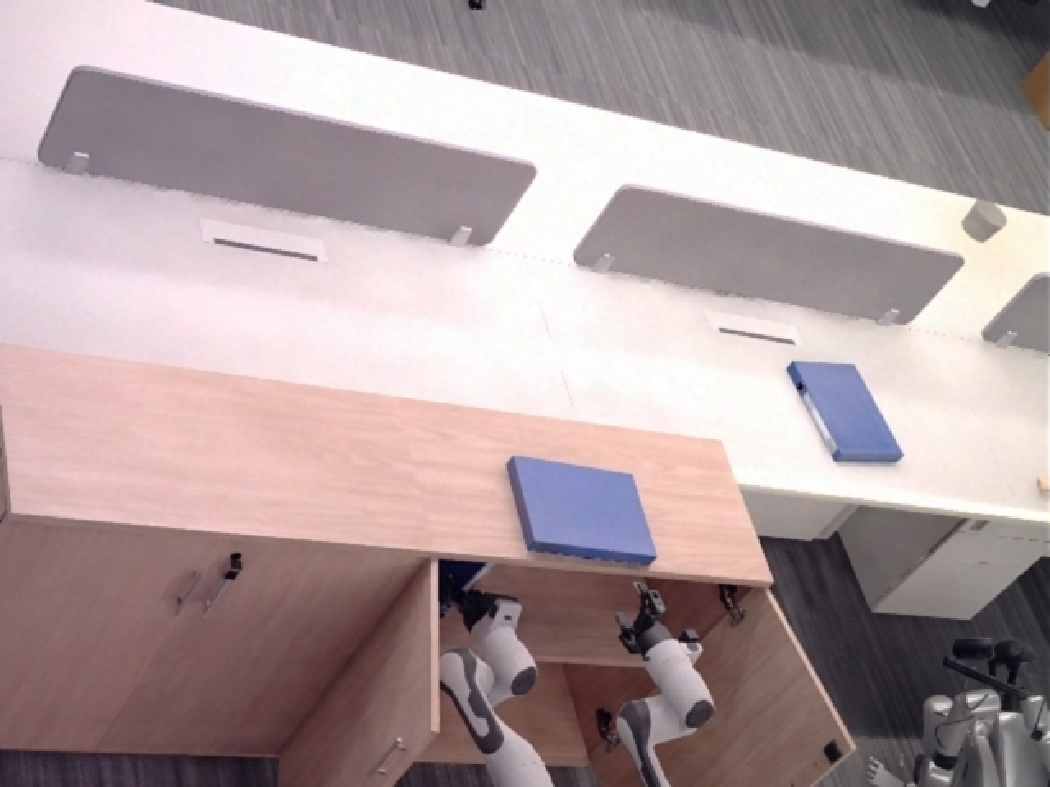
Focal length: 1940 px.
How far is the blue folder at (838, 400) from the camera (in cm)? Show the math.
Actual size ~ 32.2 cm
Opposite edges: (818, 362), (871, 462)
Size in pixels = sqrt((871 - 818)**2 + (462 - 362)**2) = 113 px
Depth = focal length * actual size / size in pixels = 1940 * 32.2 / 113 = 552.8 cm
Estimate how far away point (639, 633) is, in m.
4.137
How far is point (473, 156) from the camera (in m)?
4.685
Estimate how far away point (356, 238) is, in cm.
475.0
